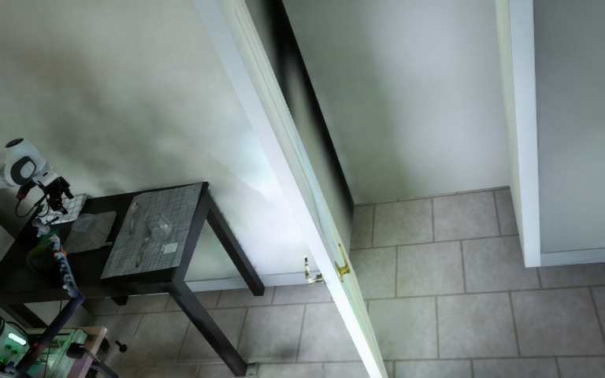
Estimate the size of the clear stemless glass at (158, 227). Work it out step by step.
Real span ≈ 12.0 cm
Opposite edges: (147, 216), (170, 239)
Span in pixels = √((170 − 147)² + (239 − 216)²) = 33 px
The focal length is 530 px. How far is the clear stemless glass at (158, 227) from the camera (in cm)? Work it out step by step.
Distance from the camera = focal length × real span / span in pixels = 530 × 12.0 / 33 = 192.7 cm
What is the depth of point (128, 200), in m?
2.309
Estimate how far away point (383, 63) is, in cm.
229.7
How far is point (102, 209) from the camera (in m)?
2.322
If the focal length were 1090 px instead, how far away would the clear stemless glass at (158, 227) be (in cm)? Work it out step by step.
Distance from the camera = focal length × real span / span in pixels = 1090 × 12.0 / 33 = 396.4 cm
